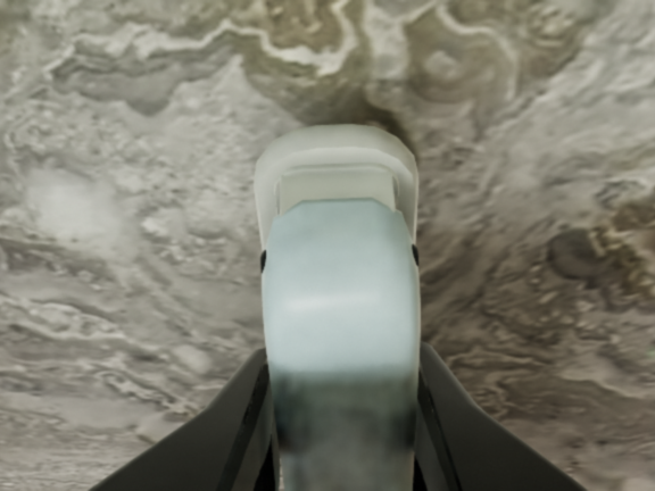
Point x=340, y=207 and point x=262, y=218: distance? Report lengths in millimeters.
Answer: 18
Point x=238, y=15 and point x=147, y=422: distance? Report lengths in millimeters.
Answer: 117
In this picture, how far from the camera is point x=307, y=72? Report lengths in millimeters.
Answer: 151
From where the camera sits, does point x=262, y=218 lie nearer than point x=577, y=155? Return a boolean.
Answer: True
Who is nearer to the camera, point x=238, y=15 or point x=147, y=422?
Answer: point x=238, y=15
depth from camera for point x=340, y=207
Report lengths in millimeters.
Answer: 125
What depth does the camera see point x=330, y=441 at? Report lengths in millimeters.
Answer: 136
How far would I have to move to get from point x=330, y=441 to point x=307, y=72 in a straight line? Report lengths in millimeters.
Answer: 56
